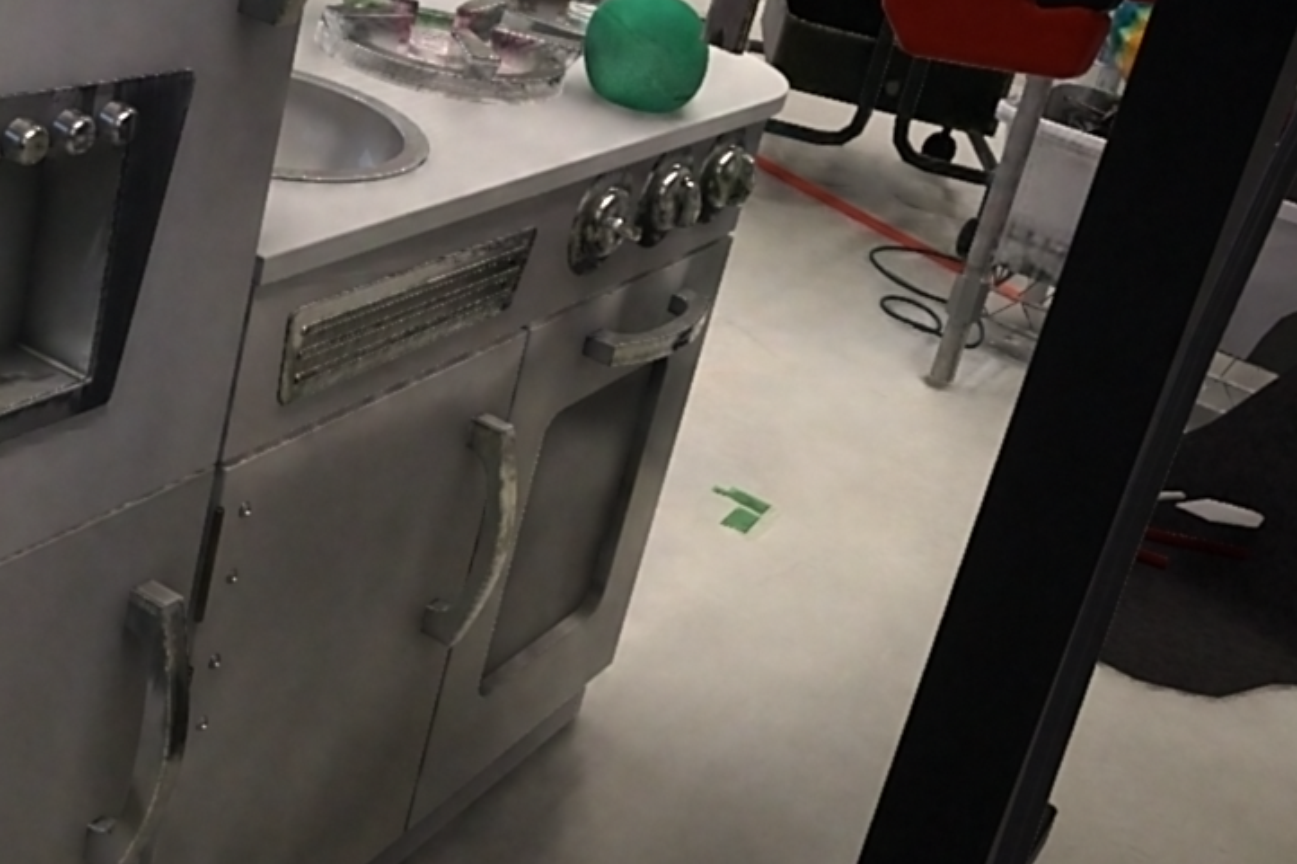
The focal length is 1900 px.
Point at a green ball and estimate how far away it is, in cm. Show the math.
Pixel: (642, 49)
Edges: (583, 51), (709, 51)
Size in the image = 709 - 583 = 126 px
True size ≈ 6.5 cm
Distance = focal length × true size / size in the image = 1900 × 6.5 / 126 = 98.0 cm
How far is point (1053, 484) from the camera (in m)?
0.741
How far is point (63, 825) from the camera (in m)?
0.712
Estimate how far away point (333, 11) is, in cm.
94.5
